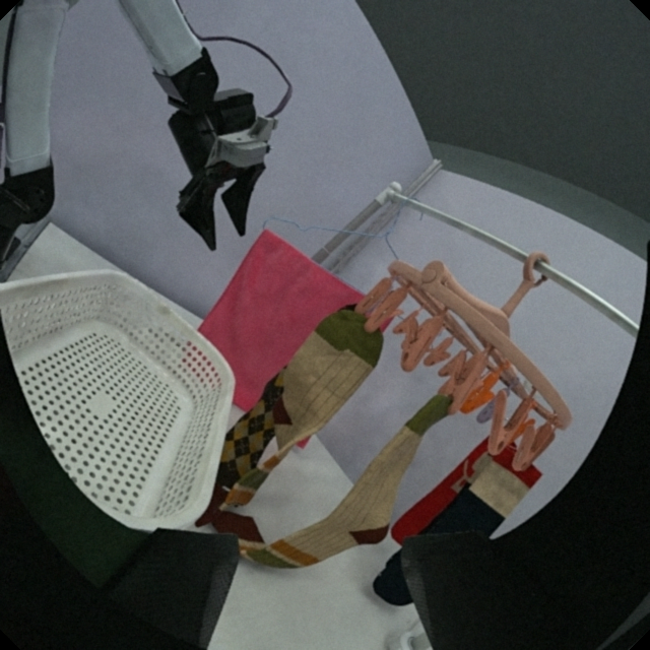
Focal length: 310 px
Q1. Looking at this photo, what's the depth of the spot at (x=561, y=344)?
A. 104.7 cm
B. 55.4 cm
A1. B

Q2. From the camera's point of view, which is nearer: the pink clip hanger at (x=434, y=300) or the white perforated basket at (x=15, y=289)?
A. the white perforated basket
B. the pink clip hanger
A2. A

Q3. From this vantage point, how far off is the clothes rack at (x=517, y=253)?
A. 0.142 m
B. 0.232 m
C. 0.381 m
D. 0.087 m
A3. C

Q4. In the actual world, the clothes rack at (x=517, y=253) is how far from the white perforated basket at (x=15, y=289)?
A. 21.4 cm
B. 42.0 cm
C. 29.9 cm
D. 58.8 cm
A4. D

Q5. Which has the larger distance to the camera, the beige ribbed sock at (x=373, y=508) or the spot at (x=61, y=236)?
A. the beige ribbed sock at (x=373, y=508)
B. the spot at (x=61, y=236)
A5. B

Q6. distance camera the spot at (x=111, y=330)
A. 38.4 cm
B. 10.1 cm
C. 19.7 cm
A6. A

